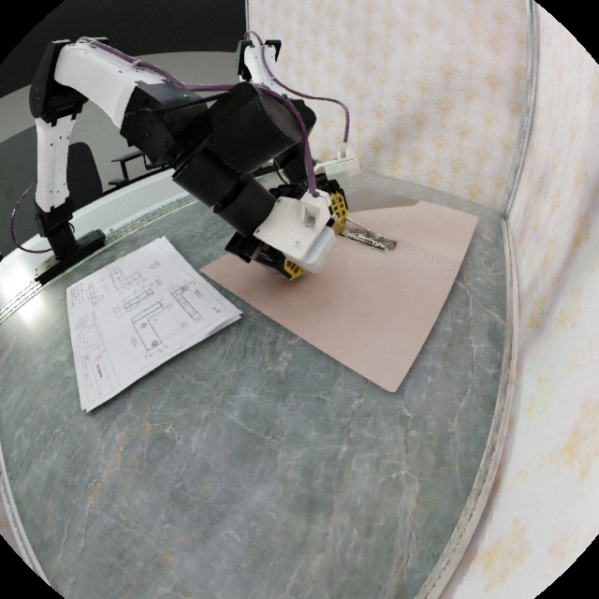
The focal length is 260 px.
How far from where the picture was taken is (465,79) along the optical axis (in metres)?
0.460

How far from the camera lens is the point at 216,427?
196 mm

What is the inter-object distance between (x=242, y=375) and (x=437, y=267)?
0.993 ft

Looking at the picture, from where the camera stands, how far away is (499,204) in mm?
625

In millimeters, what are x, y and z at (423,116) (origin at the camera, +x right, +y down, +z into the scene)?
(391, -576, 620)

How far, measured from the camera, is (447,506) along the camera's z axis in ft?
0.437

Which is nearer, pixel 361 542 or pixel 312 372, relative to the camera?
pixel 361 542

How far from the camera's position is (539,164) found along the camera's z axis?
34.1 cm

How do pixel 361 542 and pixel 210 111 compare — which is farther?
pixel 210 111

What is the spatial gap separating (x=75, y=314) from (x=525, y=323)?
65.7 cm

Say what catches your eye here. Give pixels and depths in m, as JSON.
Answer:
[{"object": "white printed sheets", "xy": [124, 335], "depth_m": 0.269}]

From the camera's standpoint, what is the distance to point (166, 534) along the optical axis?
12.0 cm

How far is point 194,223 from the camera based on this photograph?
50.3cm

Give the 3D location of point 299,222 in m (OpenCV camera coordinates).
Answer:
(0.000, -0.071, 0.235)

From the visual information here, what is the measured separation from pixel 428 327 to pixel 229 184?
0.833 ft

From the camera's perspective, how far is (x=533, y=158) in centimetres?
38.8

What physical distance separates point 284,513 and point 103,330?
11.76 inches
